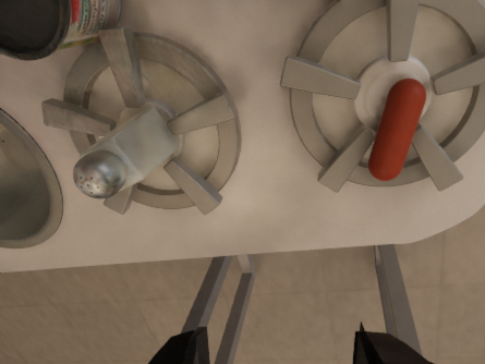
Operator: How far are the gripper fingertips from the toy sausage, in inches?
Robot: approximately 5.8 in
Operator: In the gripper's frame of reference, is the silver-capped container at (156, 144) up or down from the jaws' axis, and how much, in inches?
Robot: up 2.1 in
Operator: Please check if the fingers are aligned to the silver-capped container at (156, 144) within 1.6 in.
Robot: no
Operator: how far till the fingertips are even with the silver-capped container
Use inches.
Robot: approximately 4.9 in
